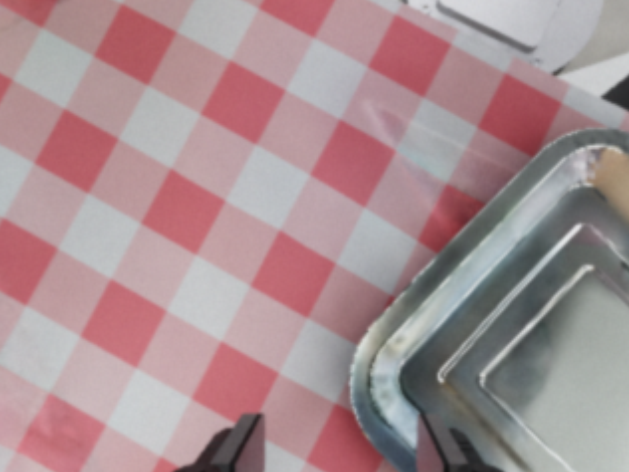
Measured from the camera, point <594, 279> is 18.8 centimetres away.
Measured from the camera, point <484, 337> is 18.8 centimetres away.
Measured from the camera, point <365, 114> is 21.1 centimetres away.
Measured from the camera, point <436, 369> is 19.0 centimetres away.
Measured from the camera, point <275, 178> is 21.1 centimetres away.
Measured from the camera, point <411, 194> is 20.4 centimetres away.
